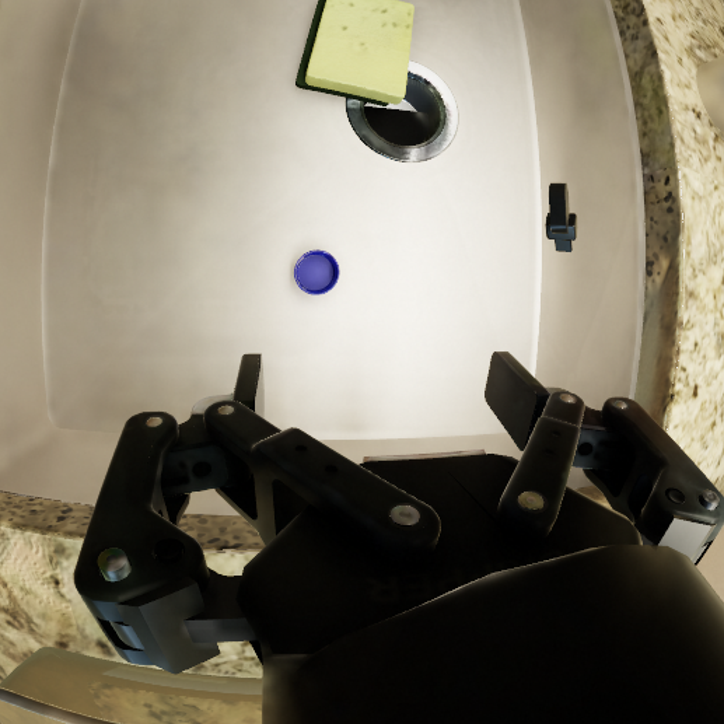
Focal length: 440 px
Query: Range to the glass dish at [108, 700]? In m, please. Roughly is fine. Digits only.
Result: 0.13
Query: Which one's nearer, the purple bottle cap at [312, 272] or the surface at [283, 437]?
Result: surface at [283, 437]
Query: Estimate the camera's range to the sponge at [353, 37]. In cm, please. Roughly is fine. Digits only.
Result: 25
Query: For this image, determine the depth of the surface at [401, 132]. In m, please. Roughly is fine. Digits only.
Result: 0.31
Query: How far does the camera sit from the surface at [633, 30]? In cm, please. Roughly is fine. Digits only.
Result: 18
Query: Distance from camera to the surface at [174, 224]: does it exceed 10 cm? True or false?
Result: True
